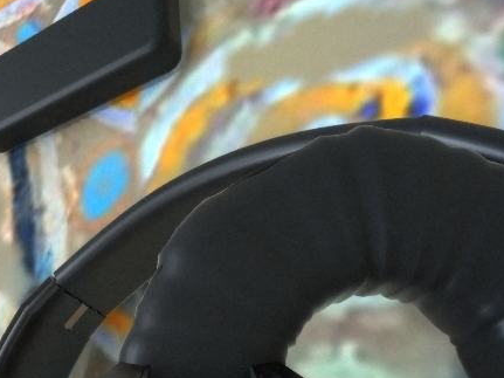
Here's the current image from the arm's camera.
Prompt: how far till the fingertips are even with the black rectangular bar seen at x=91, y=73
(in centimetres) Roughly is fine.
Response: 13 centimeters in the pointing direction.

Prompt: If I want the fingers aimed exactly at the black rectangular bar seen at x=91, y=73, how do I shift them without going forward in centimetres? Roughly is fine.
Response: Jog 4 centimeters to the left and 6 centimeters up.

